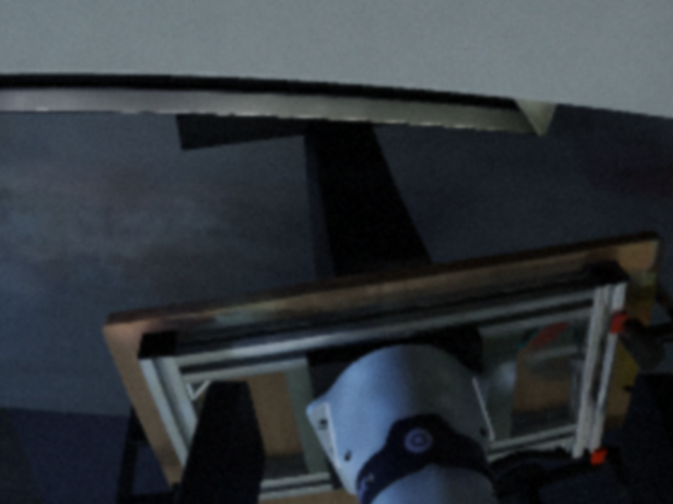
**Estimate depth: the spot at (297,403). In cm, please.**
Roughly 64.4 centimeters

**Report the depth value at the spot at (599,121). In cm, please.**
Roughly 135.0 centimeters

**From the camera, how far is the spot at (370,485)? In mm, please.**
Roughly 500 millimeters

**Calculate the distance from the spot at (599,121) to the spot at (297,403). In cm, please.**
Roughly 105.6 centimeters

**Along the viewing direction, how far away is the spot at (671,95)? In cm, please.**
Roughly 40.1 centimeters

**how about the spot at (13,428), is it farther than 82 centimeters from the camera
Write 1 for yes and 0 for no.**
1

